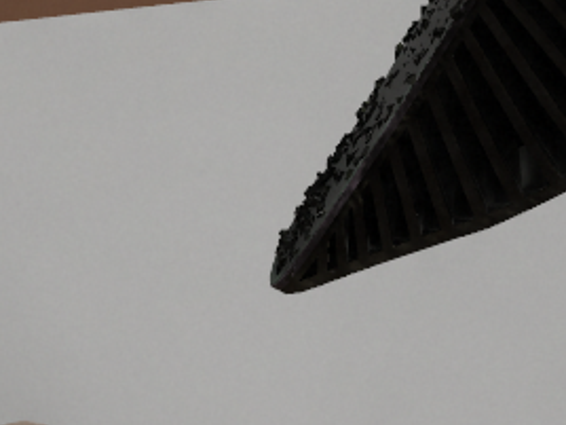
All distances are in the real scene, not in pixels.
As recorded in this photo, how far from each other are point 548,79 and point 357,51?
0.232 m

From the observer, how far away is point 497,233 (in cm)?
76.9

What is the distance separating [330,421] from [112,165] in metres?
0.081

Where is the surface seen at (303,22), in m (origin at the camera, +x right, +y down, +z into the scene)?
(0.003, -0.030, 0.831)

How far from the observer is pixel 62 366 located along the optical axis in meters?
0.734

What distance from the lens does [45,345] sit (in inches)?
29.12

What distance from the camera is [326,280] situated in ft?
1.963

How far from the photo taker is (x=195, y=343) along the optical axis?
0.740 m

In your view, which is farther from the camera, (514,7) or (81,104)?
(81,104)

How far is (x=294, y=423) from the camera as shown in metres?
0.721

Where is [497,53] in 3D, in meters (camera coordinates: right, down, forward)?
(0.024, -0.018, 0.593)

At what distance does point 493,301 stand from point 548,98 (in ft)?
0.551

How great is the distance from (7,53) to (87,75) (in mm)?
15

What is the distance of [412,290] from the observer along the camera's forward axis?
0.754 meters

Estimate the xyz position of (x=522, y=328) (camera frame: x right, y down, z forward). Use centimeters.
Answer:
(3.3, 1.6, 74.4)

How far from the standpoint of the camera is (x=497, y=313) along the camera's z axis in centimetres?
74.8

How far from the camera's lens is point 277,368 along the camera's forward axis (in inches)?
28.90

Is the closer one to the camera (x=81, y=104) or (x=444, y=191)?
(x=444, y=191)

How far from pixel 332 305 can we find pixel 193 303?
20 millimetres
